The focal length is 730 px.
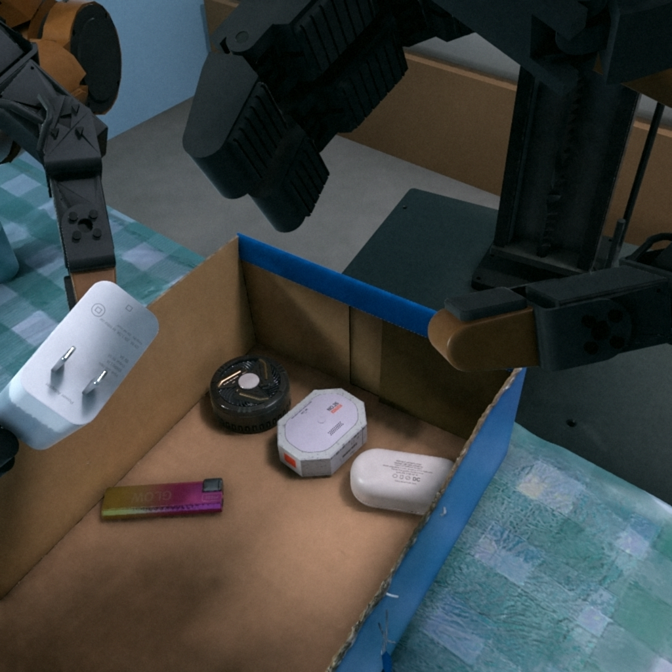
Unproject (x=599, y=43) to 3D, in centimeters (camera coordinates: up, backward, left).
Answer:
(6.3, -15.7, -5.7)

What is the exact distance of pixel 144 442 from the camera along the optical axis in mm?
525

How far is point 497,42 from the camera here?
0.173 metres

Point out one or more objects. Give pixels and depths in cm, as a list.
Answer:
- black round fan [264, 393]: 53.4 cm
- yellow pink lighter [126, 497]: 49.4 cm
- white octagonal container [327, 414]: 52.1 cm
- white charger [56, 410]: 24.4 cm

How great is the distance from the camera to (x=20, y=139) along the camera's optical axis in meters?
0.330

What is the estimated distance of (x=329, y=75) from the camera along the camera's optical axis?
8.93 inches

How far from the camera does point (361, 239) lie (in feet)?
6.019

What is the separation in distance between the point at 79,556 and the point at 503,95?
1.592m

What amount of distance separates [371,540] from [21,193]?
1.838 ft

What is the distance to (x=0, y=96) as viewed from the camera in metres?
0.309

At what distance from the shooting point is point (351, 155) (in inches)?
83.56

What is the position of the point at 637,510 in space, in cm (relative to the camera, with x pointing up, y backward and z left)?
(-11.7, -48.8, -20.2)

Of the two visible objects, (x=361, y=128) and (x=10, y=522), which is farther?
(x=361, y=128)

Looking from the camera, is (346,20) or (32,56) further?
(32,56)

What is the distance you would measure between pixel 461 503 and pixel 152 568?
0.200 m

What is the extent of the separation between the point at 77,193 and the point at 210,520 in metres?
0.256

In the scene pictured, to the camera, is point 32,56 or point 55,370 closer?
point 55,370

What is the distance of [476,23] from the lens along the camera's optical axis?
0.174 m
